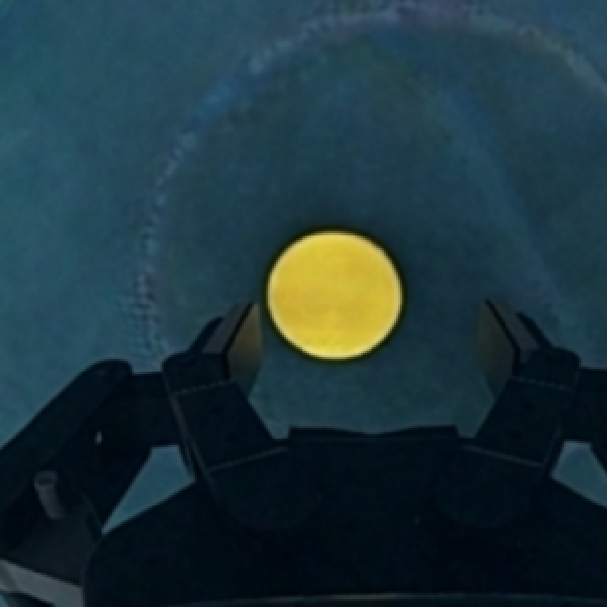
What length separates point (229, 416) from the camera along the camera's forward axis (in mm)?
84

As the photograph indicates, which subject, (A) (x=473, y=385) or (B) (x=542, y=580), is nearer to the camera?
(B) (x=542, y=580)

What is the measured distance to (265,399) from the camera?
0.678ft

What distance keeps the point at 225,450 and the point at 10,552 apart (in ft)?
0.137

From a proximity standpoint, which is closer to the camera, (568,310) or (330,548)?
(330,548)

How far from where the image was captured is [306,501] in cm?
6.0

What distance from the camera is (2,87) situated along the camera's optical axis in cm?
16.8

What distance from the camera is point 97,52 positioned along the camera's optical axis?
15.9cm

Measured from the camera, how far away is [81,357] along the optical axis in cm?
21.0

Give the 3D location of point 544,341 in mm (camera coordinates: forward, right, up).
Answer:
(121, 63, -11)

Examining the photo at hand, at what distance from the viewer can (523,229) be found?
0.168 metres

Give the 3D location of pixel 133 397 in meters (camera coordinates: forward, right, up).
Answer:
(0.108, -0.039, -0.022)

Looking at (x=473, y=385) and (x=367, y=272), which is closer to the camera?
(x=367, y=272)

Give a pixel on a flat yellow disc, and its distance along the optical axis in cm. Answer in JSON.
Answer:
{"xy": [314, 288], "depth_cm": 17.8}

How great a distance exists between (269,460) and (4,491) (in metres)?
0.046

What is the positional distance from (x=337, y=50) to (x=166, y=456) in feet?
0.627

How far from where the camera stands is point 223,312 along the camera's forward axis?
19.3cm

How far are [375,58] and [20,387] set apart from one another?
0.727 ft
